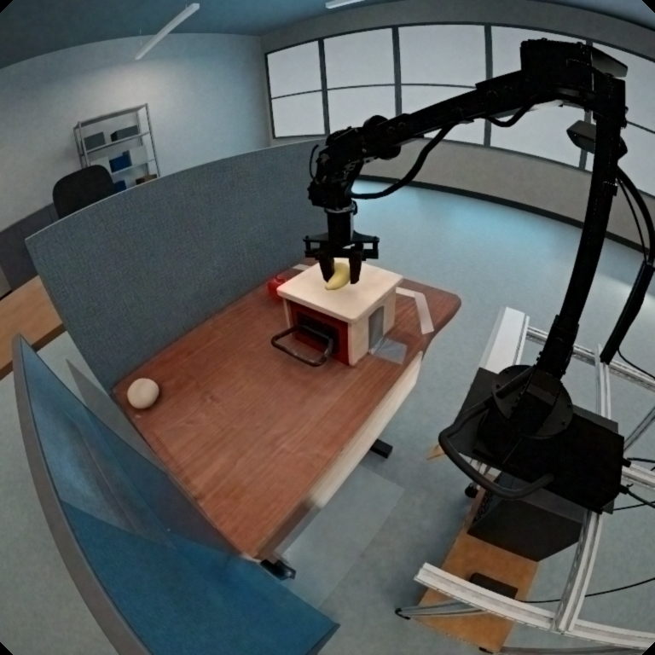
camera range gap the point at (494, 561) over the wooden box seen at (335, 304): 15.6 cm
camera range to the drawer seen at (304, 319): 49.7 cm
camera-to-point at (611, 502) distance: 22.1 cm
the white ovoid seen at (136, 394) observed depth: 41.4 cm
